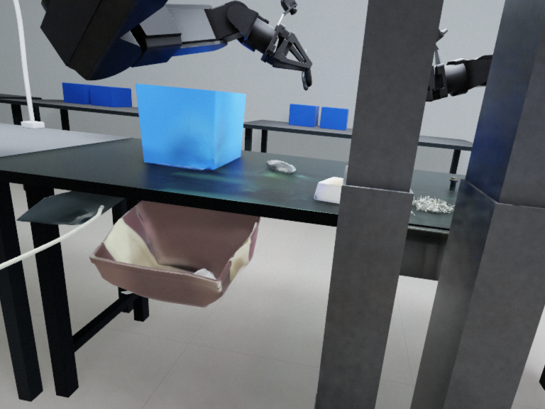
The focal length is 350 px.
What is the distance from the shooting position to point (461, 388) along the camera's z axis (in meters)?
0.24

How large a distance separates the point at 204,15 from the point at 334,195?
17.03 inches

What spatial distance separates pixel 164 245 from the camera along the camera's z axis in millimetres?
714

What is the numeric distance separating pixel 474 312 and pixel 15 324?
1.14m

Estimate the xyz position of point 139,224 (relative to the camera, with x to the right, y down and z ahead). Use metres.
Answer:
(-0.249, 0.038, 0.687)

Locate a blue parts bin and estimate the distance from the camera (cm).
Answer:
(195, 118), 83.8 cm

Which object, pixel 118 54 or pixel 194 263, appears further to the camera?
pixel 194 263

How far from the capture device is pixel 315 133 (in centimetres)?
220.7

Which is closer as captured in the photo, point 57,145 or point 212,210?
point 212,210

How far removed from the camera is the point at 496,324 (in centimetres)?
21.9

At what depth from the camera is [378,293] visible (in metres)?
0.23

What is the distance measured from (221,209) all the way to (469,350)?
486 mm

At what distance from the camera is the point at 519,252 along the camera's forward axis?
0.20 metres

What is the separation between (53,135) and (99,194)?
66.8cm

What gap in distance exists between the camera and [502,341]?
0.725ft

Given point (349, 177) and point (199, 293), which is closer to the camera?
point (349, 177)

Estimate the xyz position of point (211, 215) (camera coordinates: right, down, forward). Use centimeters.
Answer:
(-11.2, 2.1, 67.0)

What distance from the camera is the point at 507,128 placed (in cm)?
20.0
